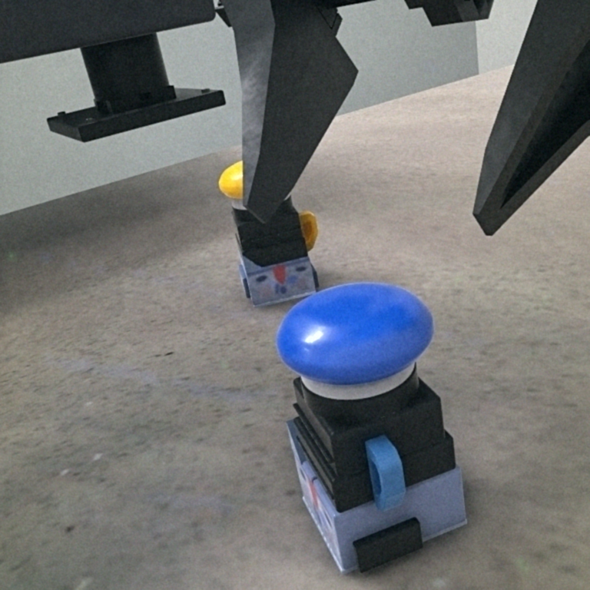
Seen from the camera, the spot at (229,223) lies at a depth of 49.0 centimetres.
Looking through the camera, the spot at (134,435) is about 26.0 centimetres away.
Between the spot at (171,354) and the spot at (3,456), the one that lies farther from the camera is the spot at (171,354).
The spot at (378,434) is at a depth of 16.8 centimetres.
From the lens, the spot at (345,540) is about 17.6 centimetres away.
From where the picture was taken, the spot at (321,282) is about 36.2 centimetres away.
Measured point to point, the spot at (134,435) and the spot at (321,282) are 14.2 centimetres apart.
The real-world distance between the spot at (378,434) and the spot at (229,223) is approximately 34.0 centimetres.
